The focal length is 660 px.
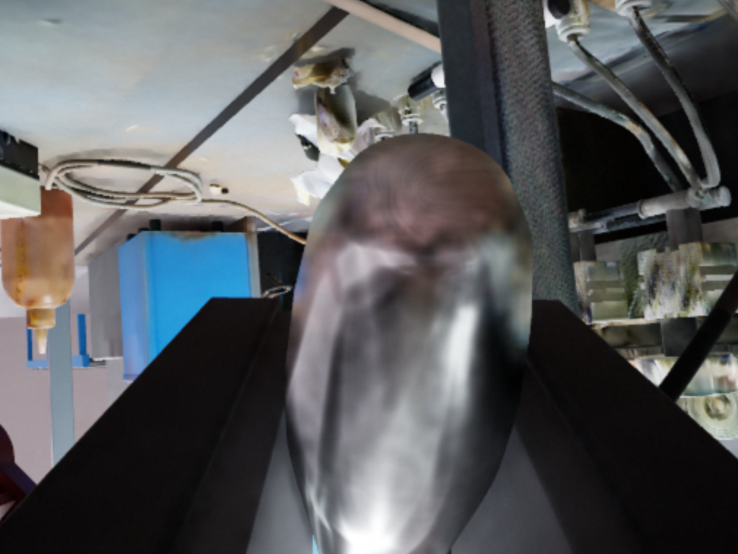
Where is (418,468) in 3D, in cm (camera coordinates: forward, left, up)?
(3.1, -0.2, -0.9)

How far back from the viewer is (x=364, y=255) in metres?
0.02

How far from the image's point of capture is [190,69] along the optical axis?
1.533 feet

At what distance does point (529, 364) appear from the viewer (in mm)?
49

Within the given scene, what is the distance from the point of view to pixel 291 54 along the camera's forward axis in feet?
1.45

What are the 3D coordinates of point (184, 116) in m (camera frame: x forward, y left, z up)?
(0.559, 0.155, 0.136)

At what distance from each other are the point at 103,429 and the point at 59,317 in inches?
65.51

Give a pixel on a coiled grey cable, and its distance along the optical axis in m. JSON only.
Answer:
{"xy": [170, 171], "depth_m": 0.658}

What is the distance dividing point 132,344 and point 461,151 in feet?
3.14

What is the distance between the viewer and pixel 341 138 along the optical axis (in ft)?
1.56

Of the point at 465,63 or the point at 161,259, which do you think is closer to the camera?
the point at 465,63

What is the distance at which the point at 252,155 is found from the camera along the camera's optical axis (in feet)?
2.12

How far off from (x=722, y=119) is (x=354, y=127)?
0.34m

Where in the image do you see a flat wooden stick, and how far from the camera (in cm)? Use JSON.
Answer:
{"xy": [395, 25], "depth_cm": 38.7}

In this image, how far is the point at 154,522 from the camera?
29 mm

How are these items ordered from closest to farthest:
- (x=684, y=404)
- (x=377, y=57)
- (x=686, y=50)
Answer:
(x=377, y=57)
(x=686, y=50)
(x=684, y=404)

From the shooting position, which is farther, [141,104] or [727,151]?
[727,151]

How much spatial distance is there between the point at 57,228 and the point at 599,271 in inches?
22.80

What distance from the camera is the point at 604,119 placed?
605 mm
